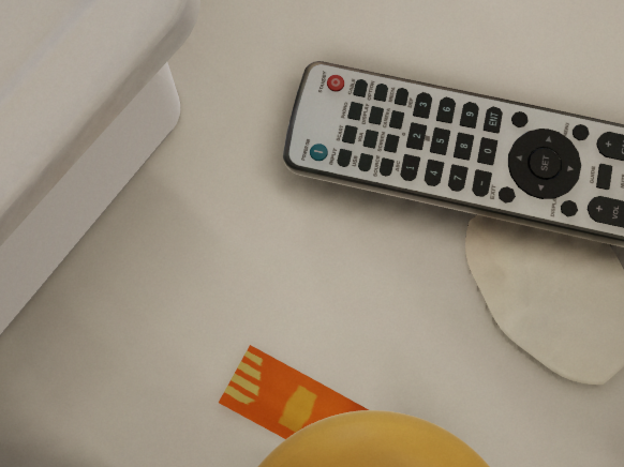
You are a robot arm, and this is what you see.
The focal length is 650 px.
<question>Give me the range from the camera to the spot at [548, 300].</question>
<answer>~0.275 meters</answer>
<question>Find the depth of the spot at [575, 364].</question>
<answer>~0.271 meters</answer>
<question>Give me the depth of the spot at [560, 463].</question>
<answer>~0.272 meters</answer>
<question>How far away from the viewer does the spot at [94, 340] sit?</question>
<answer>~0.289 meters</answer>
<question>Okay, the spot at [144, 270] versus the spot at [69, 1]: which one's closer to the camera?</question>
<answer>the spot at [69, 1]</answer>
